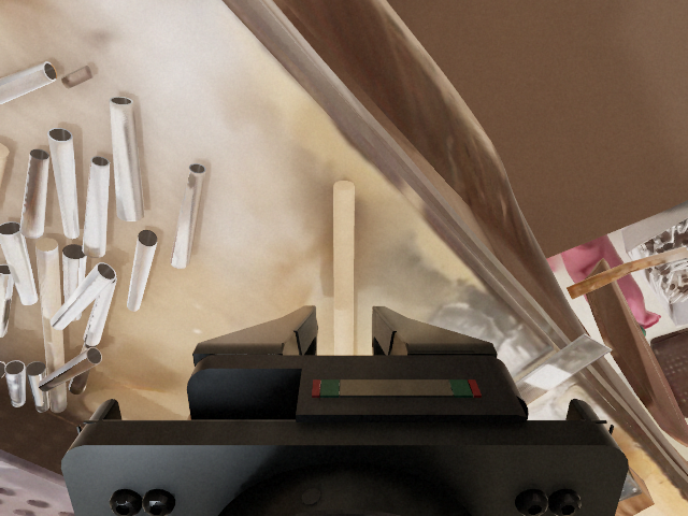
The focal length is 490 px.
In the wrist camera image, the vertical offset of the wooden stick at (341, 337) from the gripper's pointing line is 15 millimetres down.
Aligning the TCP with point (145, 278) requires a shift to the left.
To bring the jaws onto point (59, 327) vertically in the wrist view, the gripper should travel 7 millimetres down.
Measured at the fingertips, my distance to point (41, 281) is 120 millimetres.
The lateral correction needed for point (59, 327) is to the left.
Looking down the gripper's axis, the fingertips are behind point (145, 278) by 9 millimetres.
In the gripper's frame, point (145, 278) sits relative to its pointing line, up or down, at 14 millimetres up.
